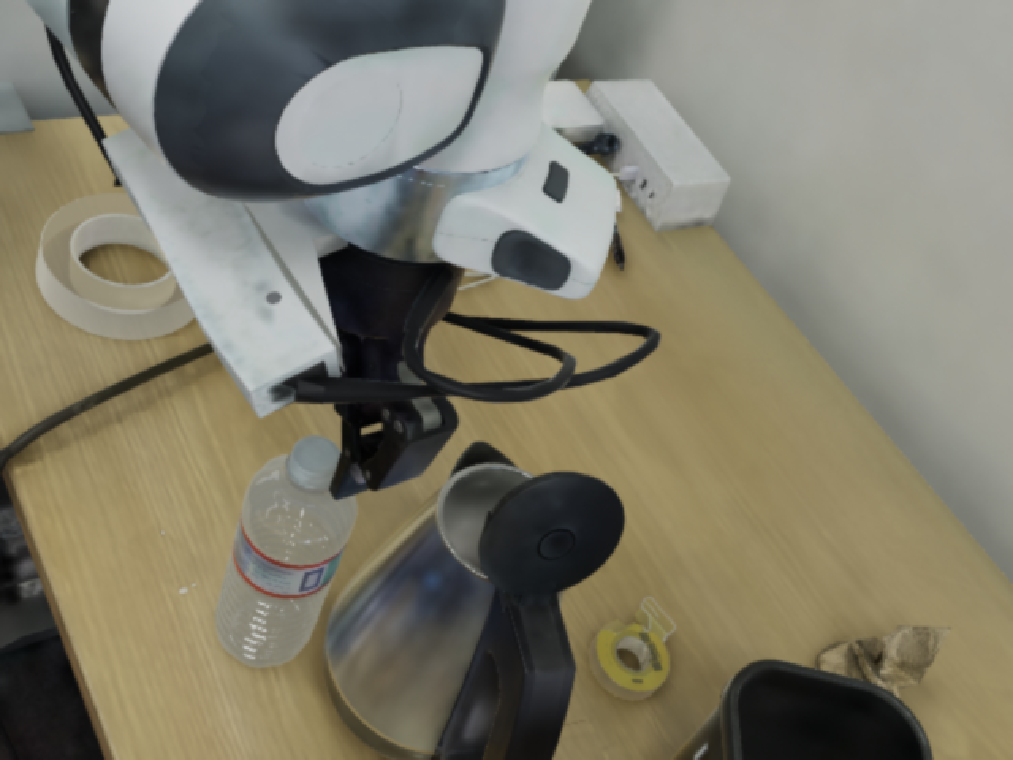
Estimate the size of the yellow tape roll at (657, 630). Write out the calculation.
Physical span ≈ 5.4 cm
Opposite edges: (610, 622), (661, 682)
Apparent span = √((661 − 610)² + (682 − 622)²) = 79 px
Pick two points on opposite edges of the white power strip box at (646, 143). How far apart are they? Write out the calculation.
Physical span ≈ 19.6 cm
Opposite edges: (599, 80), (708, 226)
Apparent span = √((708 − 599)² + (226 − 80)²) = 182 px
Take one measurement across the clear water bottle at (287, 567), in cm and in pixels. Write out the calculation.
Physical span ≈ 6.1 cm
Opposite edges: (232, 546), (330, 584)
Apparent span = √((330 − 232)² + (584 − 546)²) = 105 px
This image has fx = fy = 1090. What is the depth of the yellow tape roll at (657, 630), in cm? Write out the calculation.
Depth = focal length × physical span ÷ apparent span = 1090 × 5.4 ÷ 79 = 74.5 cm
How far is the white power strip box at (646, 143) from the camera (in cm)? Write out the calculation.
Depth = focal length × physical span ÷ apparent span = 1090 × 19.6 ÷ 182 = 117.4 cm
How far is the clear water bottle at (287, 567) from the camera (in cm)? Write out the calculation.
Depth = focal length × physical span ÷ apparent span = 1090 × 6.1 ÷ 105 = 63.3 cm
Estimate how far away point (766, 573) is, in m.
0.882
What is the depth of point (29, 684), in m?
1.397
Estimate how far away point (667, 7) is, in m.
1.291
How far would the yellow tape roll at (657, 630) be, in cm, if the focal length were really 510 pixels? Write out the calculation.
Depth = focal length × physical span ÷ apparent span = 510 × 5.4 ÷ 79 = 34.9 cm
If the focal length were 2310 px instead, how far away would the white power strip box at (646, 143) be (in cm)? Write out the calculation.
Depth = focal length × physical span ÷ apparent span = 2310 × 19.6 ÷ 182 = 248.8 cm
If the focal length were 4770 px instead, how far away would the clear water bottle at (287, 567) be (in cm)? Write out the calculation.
Depth = focal length × physical span ÷ apparent span = 4770 × 6.1 ÷ 105 = 277.1 cm
